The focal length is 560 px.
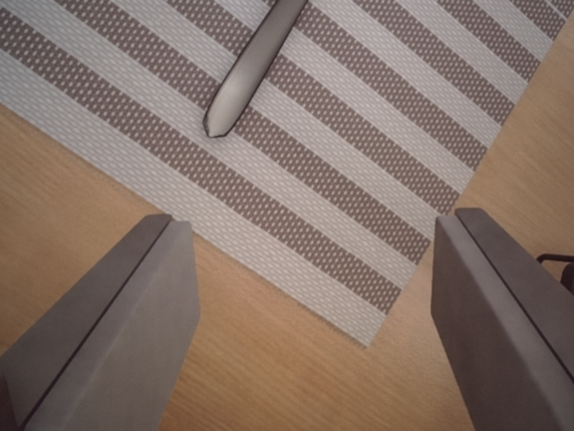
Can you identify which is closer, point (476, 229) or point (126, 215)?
point (476, 229)

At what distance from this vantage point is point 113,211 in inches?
7.52

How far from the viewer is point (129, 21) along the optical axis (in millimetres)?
190

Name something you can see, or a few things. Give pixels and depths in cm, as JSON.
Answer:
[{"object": "black wire utensil basket", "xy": [571, 278], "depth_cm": 20.0}]

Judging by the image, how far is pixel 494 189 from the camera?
22.9cm

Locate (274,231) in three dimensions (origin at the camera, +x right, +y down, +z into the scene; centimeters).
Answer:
(-0.4, 0.6, 20.3)

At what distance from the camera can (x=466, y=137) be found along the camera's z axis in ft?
0.73

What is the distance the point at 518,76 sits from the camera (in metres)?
0.23

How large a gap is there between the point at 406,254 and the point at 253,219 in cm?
6.2

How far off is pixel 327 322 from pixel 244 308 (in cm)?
3.2

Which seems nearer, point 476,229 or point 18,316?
point 476,229

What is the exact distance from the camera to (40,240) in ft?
0.61

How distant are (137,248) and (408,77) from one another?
16.6 cm

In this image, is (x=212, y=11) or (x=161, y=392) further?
(x=212, y=11)

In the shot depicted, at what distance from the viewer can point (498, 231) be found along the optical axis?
0.08 m

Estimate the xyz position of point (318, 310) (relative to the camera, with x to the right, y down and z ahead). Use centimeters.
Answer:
(1.2, 3.5, 20.7)

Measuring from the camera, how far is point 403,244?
0.707 ft
